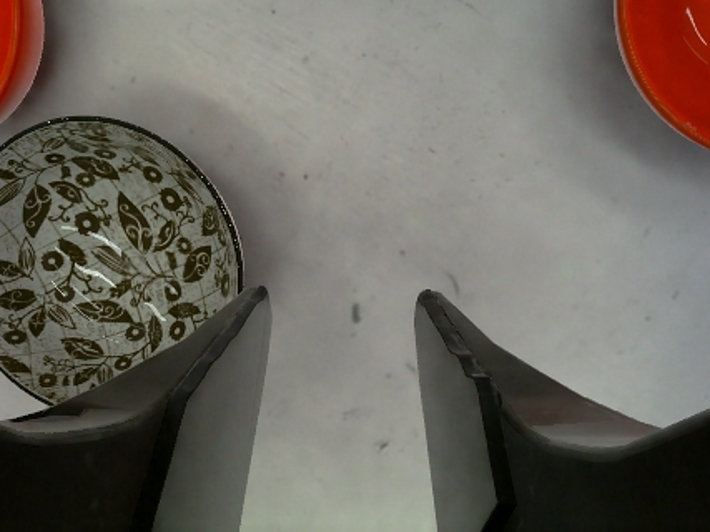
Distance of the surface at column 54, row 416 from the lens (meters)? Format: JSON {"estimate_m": 0.077}
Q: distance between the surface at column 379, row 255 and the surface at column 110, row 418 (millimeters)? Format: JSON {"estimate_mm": 224}
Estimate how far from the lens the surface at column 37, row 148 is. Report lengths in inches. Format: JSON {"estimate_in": 9.9}
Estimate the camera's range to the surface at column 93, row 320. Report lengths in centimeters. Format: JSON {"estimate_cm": 29.2}
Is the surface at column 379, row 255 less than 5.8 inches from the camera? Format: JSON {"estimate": false}
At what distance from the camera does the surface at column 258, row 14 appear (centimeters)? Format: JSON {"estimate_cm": 27.9}
